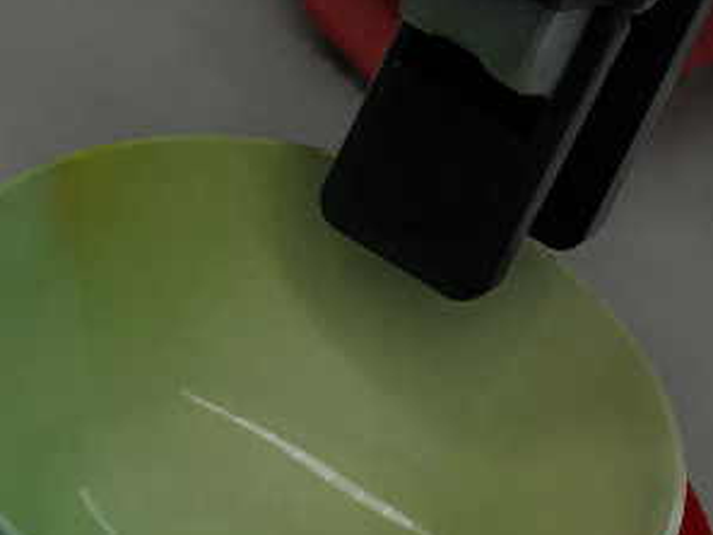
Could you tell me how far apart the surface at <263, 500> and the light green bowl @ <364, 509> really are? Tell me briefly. Estimated: 1.2 centimeters.
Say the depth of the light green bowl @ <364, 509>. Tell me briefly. Roughly 33.2 centimeters.
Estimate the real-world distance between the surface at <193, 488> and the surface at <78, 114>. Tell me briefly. 6.9 centimeters or so.
